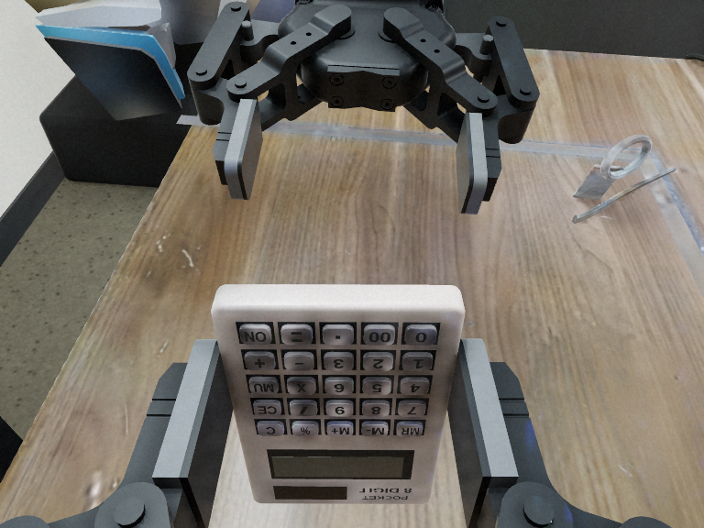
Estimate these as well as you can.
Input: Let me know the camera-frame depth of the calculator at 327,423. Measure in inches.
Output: 5.5 inches
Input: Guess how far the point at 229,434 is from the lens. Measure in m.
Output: 0.322 meters
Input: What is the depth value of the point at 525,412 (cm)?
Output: 11.6 centimeters
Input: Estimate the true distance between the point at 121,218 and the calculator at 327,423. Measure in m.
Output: 1.748 meters
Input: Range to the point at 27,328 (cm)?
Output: 142.1 centimeters
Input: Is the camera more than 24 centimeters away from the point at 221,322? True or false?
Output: False
